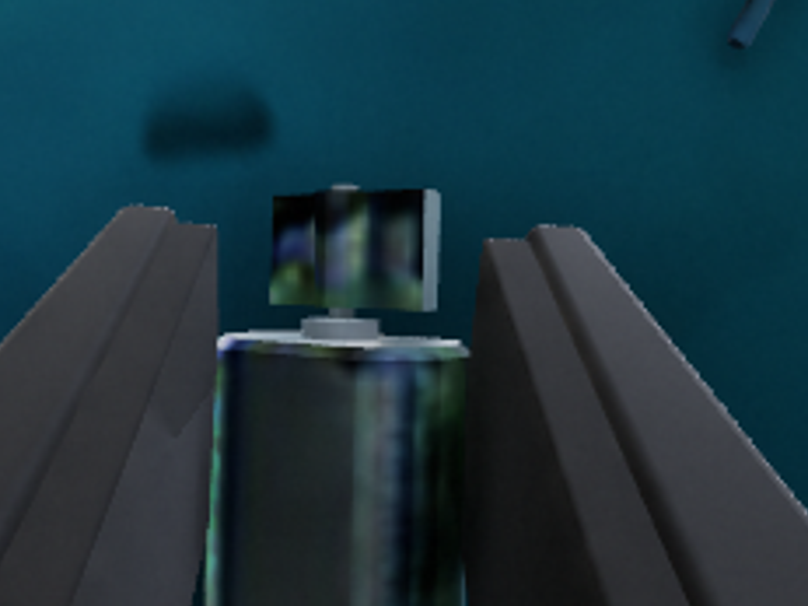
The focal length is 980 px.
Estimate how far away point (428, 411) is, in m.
0.068
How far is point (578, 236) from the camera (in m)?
0.067
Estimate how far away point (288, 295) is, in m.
0.079
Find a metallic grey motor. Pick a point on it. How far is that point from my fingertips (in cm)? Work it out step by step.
Where the fingertips would meet: pixel (341, 367), depth ≈ 7.4 cm
Metallic grey motor: pixel (376, 576), depth ≈ 6.6 cm
Forward = object depth - fingertip depth = 6.6 - 7.4 = -0.8 cm
Right of the fingertips ≈ 0.2 cm
Down from the fingertips ≈ 1.4 cm
Straight-line distance = √(forward² + right² + down²) = √((-0.8)² + 0.2² + 1.4²) = 1.6 cm
